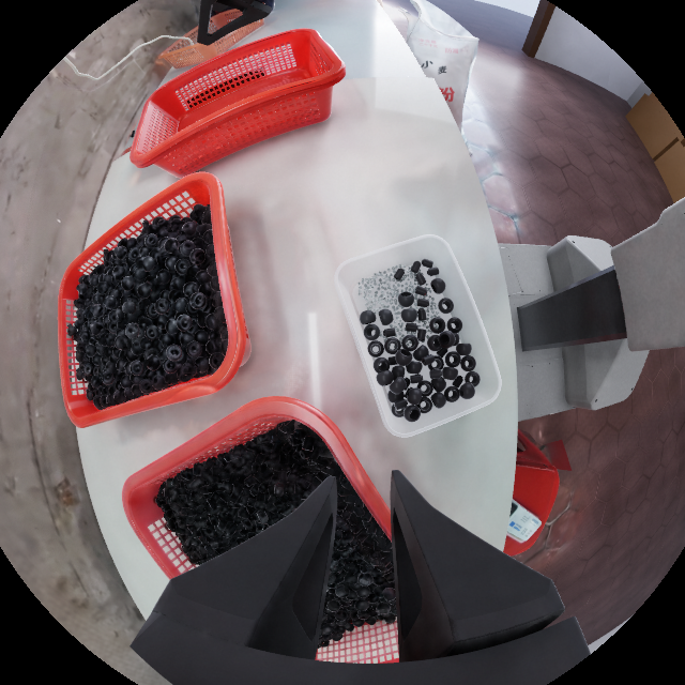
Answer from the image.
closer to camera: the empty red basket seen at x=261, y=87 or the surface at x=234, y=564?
Looking at the empty red basket seen at x=261, y=87 and the surface at x=234, y=564, the camera sits closer to the surface at x=234, y=564.

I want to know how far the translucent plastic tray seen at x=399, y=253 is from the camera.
The estimated depth of the translucent plastic tray seen at x=399, y=253 from the camera is 27 cm.

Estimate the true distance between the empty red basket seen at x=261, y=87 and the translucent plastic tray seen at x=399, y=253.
distance from the empty red basket seen at x=261, y=87 to the translucent plastic tray seen at x=399, y=253 is roughly 45 cm

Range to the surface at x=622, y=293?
The camera sees the surface at x=622, y=293 at a depth of 26 cm.

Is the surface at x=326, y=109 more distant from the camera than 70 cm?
nope

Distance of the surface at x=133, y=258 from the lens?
Along the camera's viewing axis, the surface at x=133, y=258 is 26 cm out.

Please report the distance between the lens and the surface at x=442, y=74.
In camera coordinates, the surface at x=442, y=74 has a depth of 53 cm.

